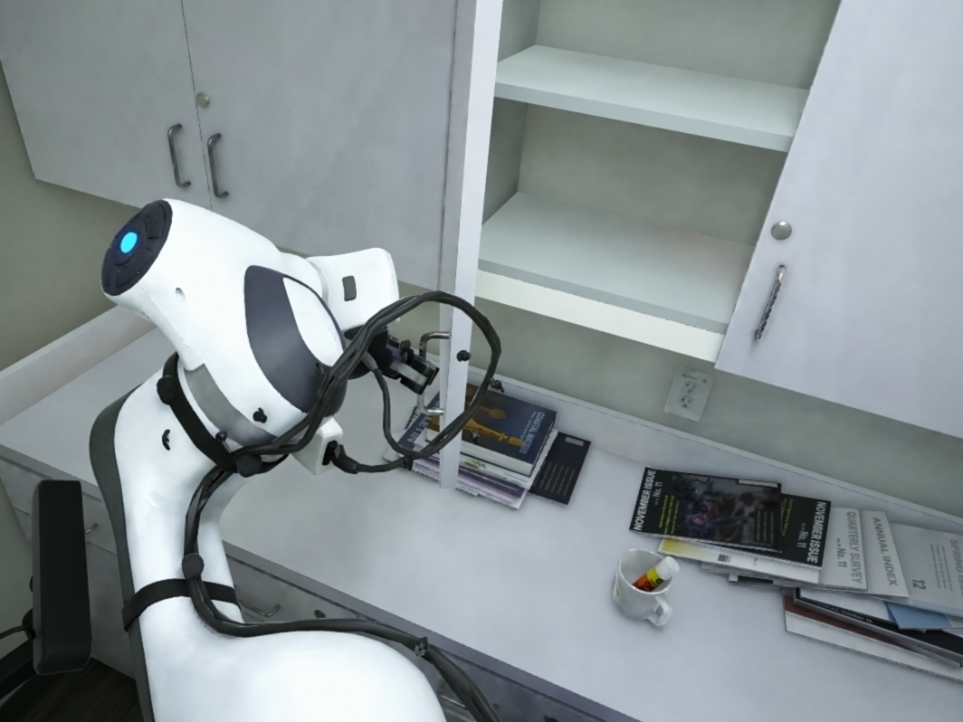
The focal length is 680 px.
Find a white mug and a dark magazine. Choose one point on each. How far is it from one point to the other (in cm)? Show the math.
White mug: pixel (623, 598), depth ~ 117.2 cm
Dark magazine: pixel (667, 503), depth ~ 140.3 cm
Difference across the image ~ 18.0 cm
Depth difference = 140.3 - 117.2 = 23.1 cm
Total distance = sqrt(difference across the image**2 + depth difference**2) = sqrt(18.0**2 + 23.1**2) = 29.3 cm
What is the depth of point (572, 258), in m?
1.110
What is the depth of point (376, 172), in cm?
105.1
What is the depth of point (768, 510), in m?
1.333
